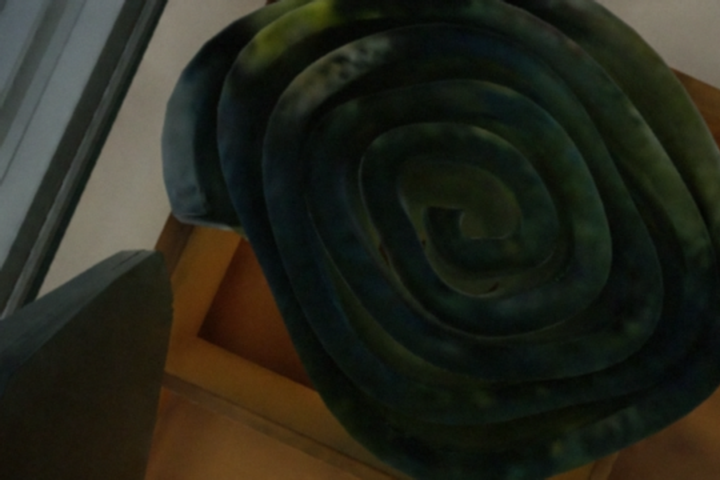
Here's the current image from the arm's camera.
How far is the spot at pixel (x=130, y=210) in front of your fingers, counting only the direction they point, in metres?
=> In the pointing direction, the distance still to close between the jaws and the spot at pixel (x=130, y=210) is 0.051 m.
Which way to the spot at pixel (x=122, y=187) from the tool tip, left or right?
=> To line up with the spot at pixel (x=122, y=187), the gripper must shift left.
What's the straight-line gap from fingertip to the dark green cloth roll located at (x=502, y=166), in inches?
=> From the fingertips, the distance to the dark green cloth roll located at (x=502, y=166) comes to 0.5 in.
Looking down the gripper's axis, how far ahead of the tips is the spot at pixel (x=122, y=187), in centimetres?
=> Depth-wise, along the approach, the spot at pixel (x=122, y=187) lies in front of the fingers by 5.6 cm.
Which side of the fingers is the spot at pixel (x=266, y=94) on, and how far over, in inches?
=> Relative to the jaws, the side-to-side position of the spot at pixel (x=266, y=94) is 1.1 in left.
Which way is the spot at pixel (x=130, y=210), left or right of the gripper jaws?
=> The side of the gripper that the spot at pixel (x=130, y=210) is on is the left.
